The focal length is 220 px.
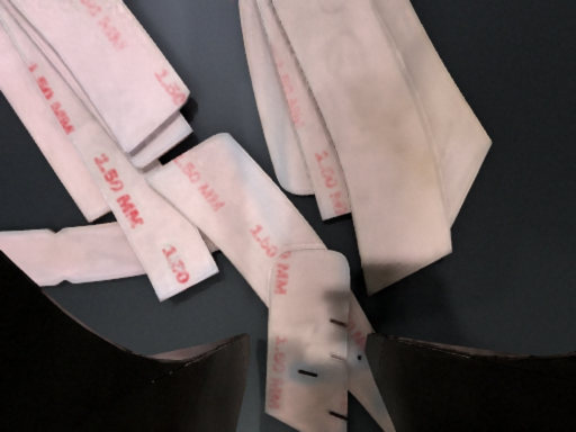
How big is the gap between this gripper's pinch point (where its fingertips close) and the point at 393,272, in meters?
0.049

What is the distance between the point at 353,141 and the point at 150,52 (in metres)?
0.105

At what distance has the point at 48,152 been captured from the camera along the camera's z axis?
0.111 m

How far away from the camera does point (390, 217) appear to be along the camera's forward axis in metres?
0.107

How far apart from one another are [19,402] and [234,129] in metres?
0.113

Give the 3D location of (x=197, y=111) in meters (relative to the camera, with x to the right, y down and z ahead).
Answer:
(-0.046, -0.053, 0.113)

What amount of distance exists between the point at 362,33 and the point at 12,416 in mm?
142

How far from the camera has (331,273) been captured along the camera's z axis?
0.111m

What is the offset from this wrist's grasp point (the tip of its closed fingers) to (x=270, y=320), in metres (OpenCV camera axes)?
(-0.018, 0.000, 0.009)

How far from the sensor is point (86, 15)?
0.103 metres

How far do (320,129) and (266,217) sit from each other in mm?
51

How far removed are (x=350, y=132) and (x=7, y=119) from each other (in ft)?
0.564

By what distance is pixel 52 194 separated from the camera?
0.114 m

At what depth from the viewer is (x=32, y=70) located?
106 millimetres

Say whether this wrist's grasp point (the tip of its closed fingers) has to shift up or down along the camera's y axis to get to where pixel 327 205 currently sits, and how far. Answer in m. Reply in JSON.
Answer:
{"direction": "up", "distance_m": 0.057}

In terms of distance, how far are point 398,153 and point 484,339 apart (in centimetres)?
11.0

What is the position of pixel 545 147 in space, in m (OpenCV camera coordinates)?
(0.133, -0.035, 0.115)

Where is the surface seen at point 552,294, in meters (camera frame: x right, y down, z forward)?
(0.141, 0.042, 0.119)

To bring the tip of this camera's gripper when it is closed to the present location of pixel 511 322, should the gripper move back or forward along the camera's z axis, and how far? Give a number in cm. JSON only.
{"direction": "forward", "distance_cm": 1.7}

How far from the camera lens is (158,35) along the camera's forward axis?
11.1 centimetres

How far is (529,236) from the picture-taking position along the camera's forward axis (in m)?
0.117

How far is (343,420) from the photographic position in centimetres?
11.4
